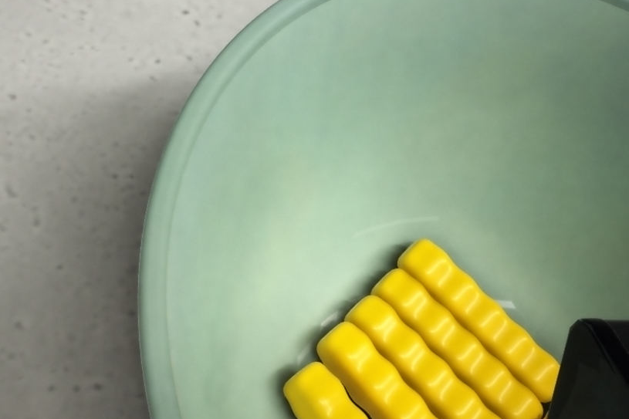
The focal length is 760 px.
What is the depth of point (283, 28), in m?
0.148
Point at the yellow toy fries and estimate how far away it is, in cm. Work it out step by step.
Pixel: (525, 363)
Endpoints: (470, 333), (498, 304)
Apparent span = √((498 − 470)² + (333 − 304)²) = 40 px
Actual span ≈ 1.1 cm
Depth = focal length × actual span / apparent span = 760 × 1.1 / 40 = 20.9 cm
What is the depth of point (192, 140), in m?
0.128
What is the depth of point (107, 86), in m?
0.235
